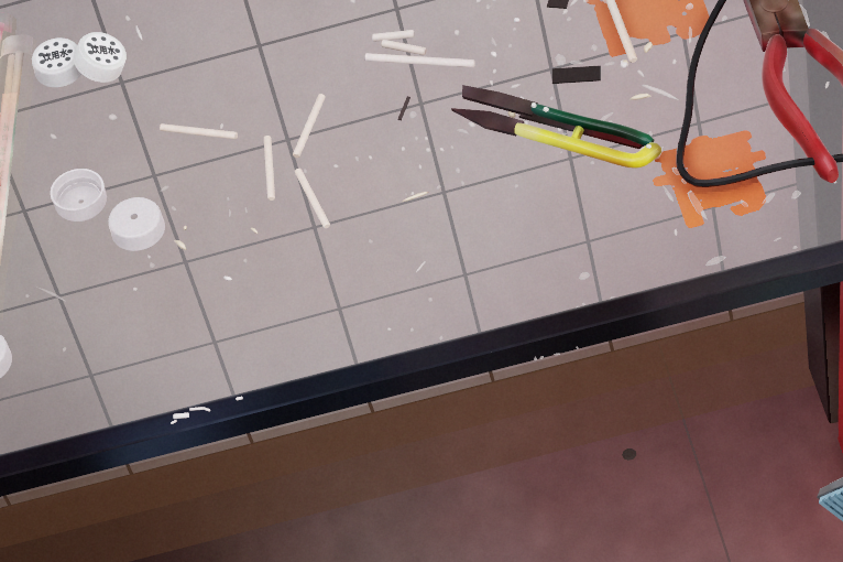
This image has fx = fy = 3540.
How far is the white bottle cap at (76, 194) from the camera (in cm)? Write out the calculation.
Real span ≈ 3.1 cm
Endpoints: (53, 201), (104, 188)
Span in pixels = √((104 − 53)² + (201 − 188)²) = 53 px
Distance from the camera = focal length × real span ÷ span in pixels = 3540 × 3.1 ÷ 53 = 207.1 cm
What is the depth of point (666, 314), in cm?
189.2
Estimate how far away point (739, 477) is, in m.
2.801
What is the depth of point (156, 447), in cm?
188.0
